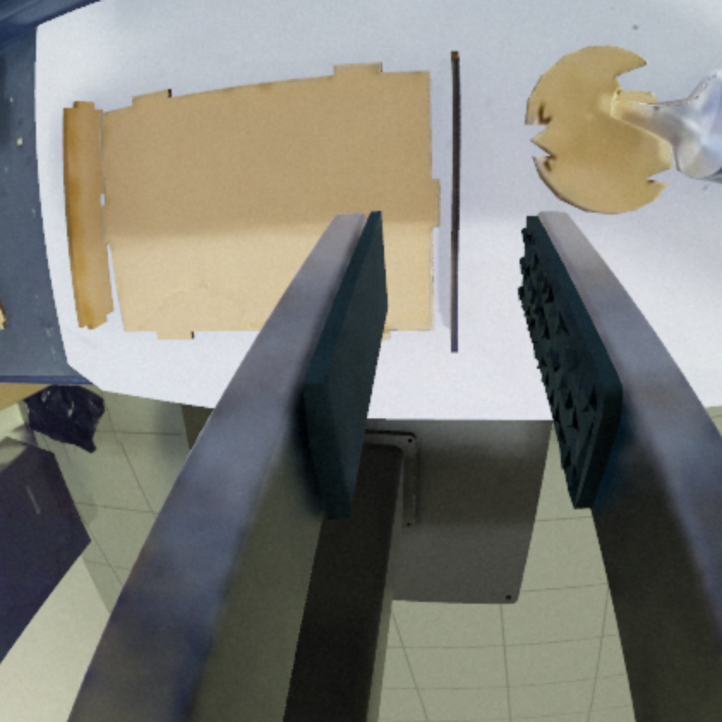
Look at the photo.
Prompt: The surface at (x=474, y=143) or the surface at (x=151, y=378): which one is nearer the camera? Tell me briefly.
Response: The closer one is the surface at (x=474, y=143).

Prompt: What's the distance from my viewpoint to the round tan wooden disc seen at (x=580, y=163)? No need to be exact. Tell me briefly.
Response: Roughly 14cm from the viewpoint.

Prompt: Could you check which is nearer to the camera, the surface at (x=415, y=534) or the surface at (x=419, y=405)? Tell me briefly.
Response: Pretty sure it's the surface at (x=419, y=405).

Prompt: How far away from the viewer does the surface at (x=376, y=318) sit? No need to be exact. Tell me briefly.
Response: Depth: 8cm.

Prompt: The surface at (x=606, y=225): more than 7cm from the lens or not?
Response: yep

